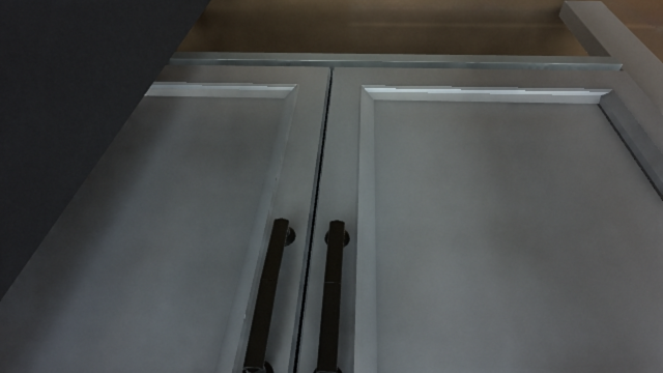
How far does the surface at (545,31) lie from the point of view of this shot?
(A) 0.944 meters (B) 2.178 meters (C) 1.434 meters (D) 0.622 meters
(D) 0.622 meters
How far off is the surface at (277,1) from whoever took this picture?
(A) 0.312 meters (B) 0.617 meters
(B) 0.617 meters
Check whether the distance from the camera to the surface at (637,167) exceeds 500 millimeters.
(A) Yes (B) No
(B) No
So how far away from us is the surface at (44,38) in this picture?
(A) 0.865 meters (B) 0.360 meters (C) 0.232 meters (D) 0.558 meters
(C) 0.232 meters
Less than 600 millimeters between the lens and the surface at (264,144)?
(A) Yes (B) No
(A) Yes
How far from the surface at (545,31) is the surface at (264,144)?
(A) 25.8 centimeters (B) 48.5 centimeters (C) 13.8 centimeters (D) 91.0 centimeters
(B) 48.5 centimeters
